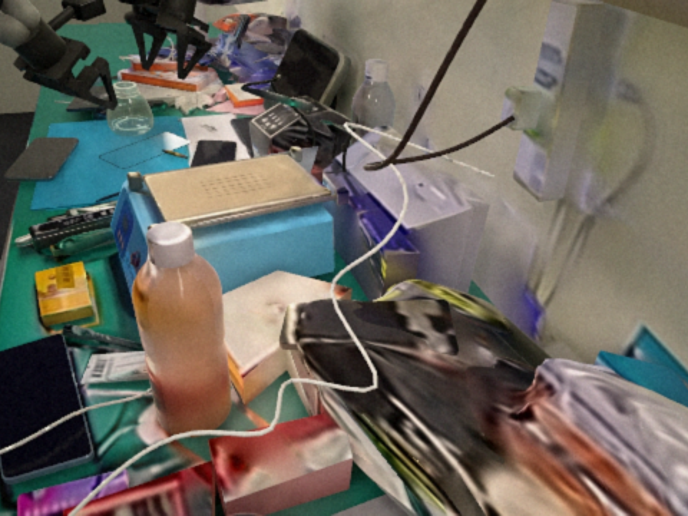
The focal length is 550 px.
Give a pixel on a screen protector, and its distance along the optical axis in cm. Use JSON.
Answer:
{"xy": [166, 139], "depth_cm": 99.6}

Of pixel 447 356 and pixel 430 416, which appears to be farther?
pixel 447 356

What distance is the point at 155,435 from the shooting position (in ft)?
1.632

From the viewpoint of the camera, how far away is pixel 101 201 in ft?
2.666

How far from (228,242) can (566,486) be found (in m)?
0.397

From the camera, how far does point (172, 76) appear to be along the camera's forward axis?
1.174 metres

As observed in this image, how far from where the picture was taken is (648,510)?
35.9 cm

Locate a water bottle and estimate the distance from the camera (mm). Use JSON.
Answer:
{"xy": [370, 108], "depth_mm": 745}

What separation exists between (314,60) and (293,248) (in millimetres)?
514

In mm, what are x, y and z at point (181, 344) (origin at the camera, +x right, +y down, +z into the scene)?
(-125, 67, 423)

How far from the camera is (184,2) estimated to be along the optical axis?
91.1 cm

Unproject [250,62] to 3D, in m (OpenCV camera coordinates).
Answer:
(-0.219, -0.457, 1.279)

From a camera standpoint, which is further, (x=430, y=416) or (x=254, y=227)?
(x=254, y=227)

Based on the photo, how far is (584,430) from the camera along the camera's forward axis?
399 millimetres

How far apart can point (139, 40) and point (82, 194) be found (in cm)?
30.4

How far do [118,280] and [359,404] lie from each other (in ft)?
1.254

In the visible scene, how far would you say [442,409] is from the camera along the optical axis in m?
0.436

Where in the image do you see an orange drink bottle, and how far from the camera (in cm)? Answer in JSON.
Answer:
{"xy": [168, 307], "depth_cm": 40.3}

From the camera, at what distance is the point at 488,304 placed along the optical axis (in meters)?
0.570

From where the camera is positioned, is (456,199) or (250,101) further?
(250,101)
